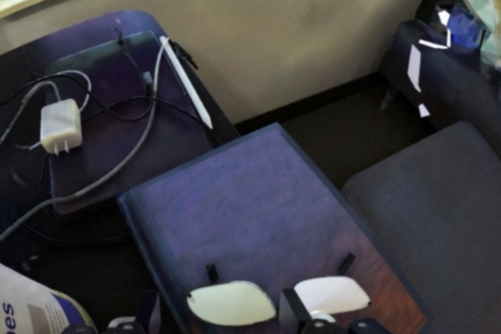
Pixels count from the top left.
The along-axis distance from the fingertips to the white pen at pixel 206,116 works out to 20cm.
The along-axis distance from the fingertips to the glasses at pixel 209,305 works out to 2cm.
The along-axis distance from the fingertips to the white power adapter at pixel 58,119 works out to 15cm.
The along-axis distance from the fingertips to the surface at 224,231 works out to 7cm.
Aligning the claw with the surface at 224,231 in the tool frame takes 1cm right and 2cm up.
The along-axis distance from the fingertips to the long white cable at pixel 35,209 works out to 10cm.
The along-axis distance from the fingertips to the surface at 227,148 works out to 12cm.
